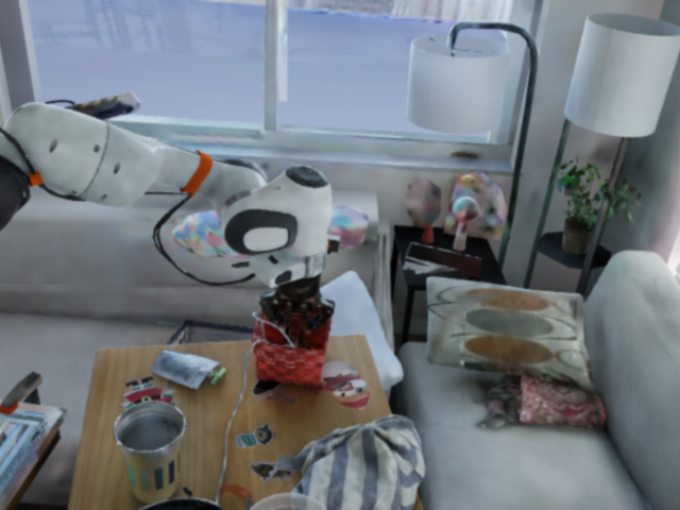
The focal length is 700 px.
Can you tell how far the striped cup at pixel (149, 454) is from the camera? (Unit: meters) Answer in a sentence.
The camera is 0.95 meters from the striped cup at pixel (149, 454).
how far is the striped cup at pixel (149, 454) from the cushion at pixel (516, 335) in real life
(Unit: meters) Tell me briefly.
~1.34 meters
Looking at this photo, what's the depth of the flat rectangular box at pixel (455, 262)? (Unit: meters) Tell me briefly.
Maybe 2.32 meters.
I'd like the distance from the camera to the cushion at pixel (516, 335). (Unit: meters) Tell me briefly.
2.05 meters or so.
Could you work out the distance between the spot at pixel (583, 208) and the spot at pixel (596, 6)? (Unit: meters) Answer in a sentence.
It comes to 0.66 meters.
